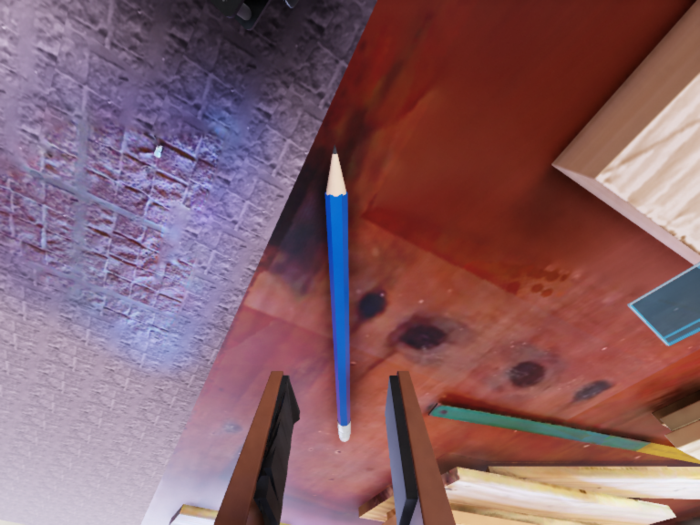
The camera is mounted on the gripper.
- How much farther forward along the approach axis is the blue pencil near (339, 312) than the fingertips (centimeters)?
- 2.4 centimeters
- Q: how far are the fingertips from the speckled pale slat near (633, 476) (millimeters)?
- 243 millimeters
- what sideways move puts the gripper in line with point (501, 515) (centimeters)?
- Right by 12.0 centimeters
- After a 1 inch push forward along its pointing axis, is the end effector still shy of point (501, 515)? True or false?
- False
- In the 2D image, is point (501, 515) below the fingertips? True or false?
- True
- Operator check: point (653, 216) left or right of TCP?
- Right
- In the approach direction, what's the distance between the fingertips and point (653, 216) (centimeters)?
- 1.1 centimeters
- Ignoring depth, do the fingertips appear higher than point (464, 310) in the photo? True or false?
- False
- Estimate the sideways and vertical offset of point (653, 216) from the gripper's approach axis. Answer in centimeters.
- Right by 9.2 centimeters; up by 6.9 centimeters
